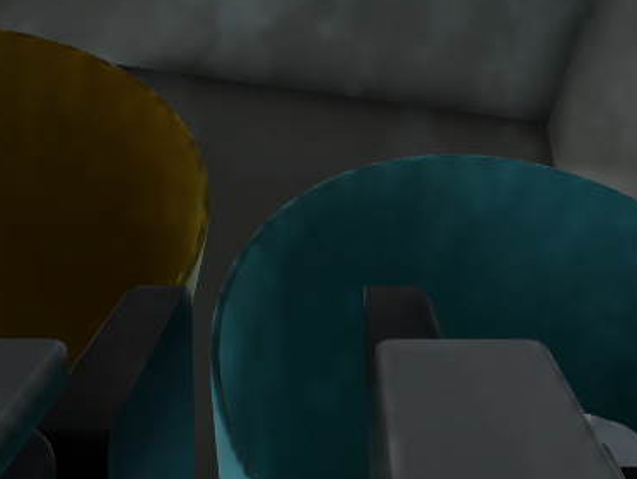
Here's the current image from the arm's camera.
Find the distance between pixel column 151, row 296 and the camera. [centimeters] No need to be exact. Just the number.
10
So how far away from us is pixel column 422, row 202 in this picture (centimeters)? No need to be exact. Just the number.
16
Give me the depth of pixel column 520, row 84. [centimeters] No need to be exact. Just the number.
30
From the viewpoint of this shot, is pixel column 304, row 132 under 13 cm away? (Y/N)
N
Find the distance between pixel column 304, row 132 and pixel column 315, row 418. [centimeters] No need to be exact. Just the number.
12
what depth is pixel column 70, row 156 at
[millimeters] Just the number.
179
